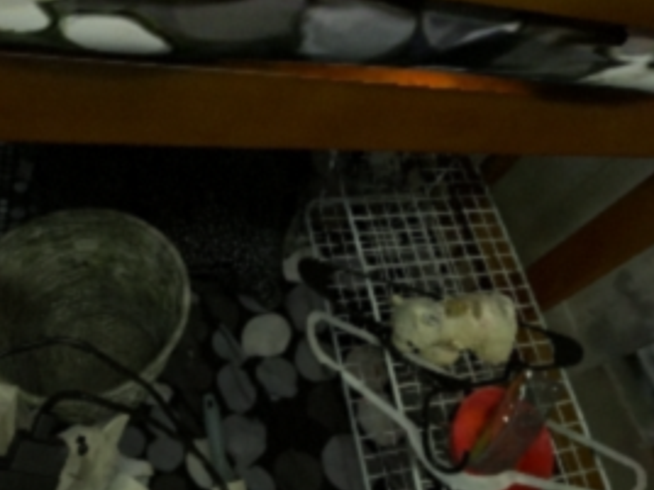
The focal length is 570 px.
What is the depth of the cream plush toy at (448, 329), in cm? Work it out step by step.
True size ≈ 15.8 cm
Edge pixels: (388, 329), (516, 329)
Size in pixels = 516 − 388 = 128 px
Depth = focal length × true size ÷ size in pixels = 570 × 15.8 ÷ 128 = 70.4 cm
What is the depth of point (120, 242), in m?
0.865
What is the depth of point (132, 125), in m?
0.426
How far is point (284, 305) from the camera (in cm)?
107.7
